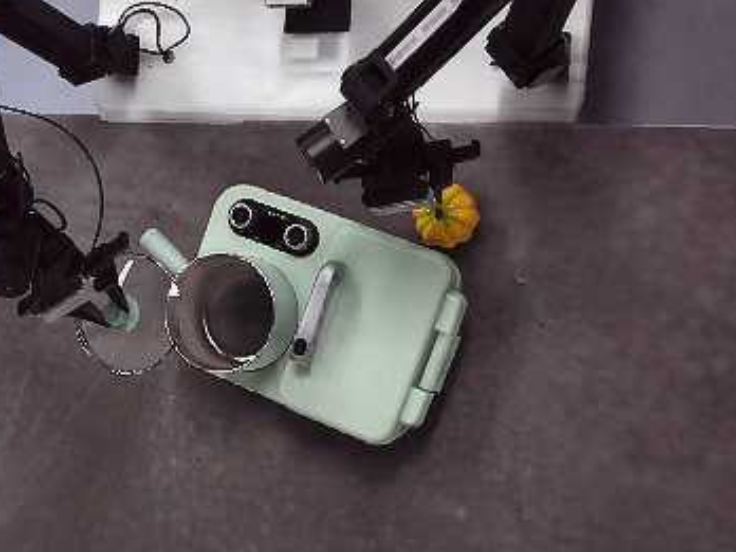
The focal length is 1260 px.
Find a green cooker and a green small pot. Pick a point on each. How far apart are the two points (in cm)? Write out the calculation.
Green cooker: pixel (388, 360), depth ≈ 160.3 cm
Green small pot: pixel (261, 320), depth ≈ 171.1 cm
Offset in the image plane ≈ 16.6 cm
Depth offset = 171.1 - 160.3 = 10.8 cm
Straight-line distance = √(offset in the image plane² + depth offset²) = √(16.6² + 10.8²) = 19.8 cm
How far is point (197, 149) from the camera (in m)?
1.80
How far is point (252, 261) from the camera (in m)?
1.63
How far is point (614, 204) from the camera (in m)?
1.57
